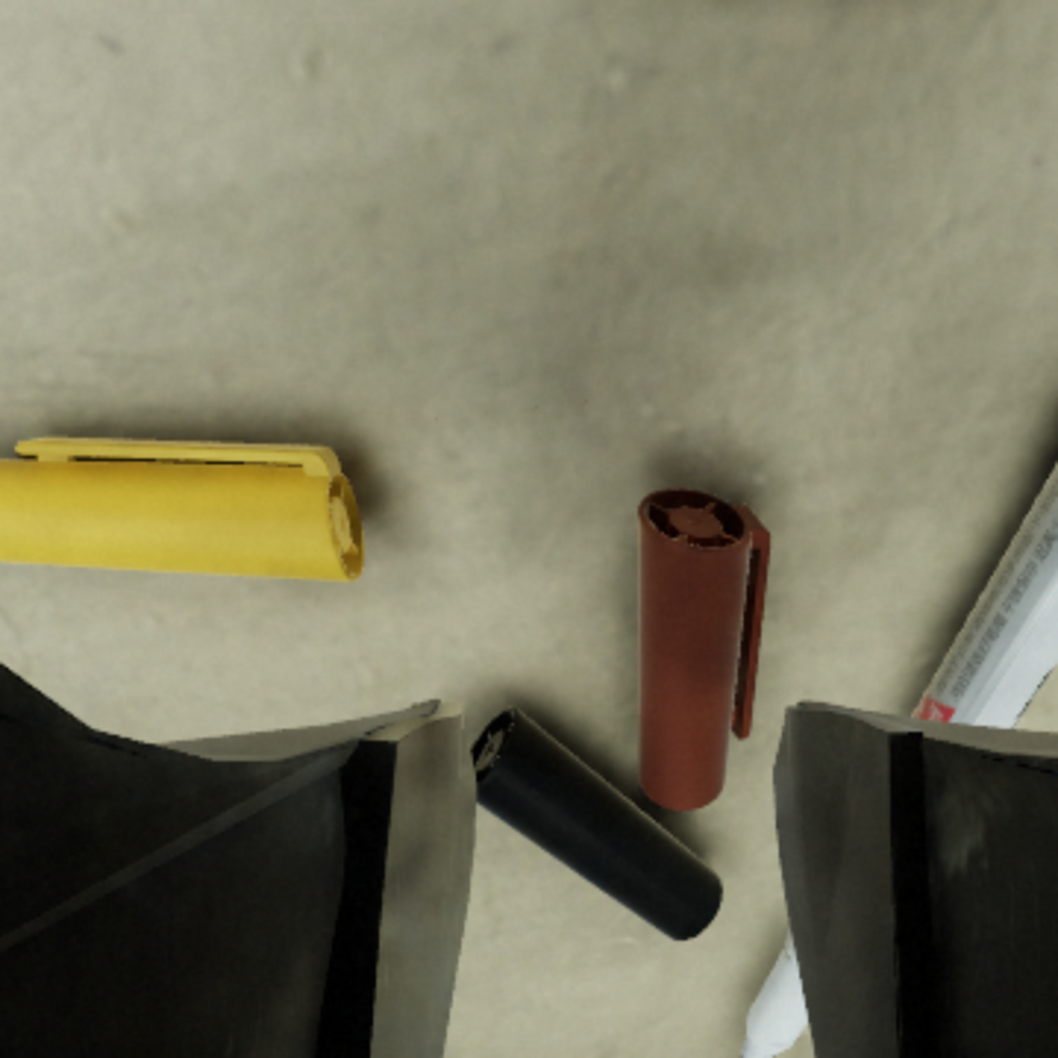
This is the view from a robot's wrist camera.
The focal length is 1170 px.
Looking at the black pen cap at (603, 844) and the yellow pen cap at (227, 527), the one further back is the black pen cap.
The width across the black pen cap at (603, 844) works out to 1 cm.
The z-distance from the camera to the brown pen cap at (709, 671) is 13 cm.
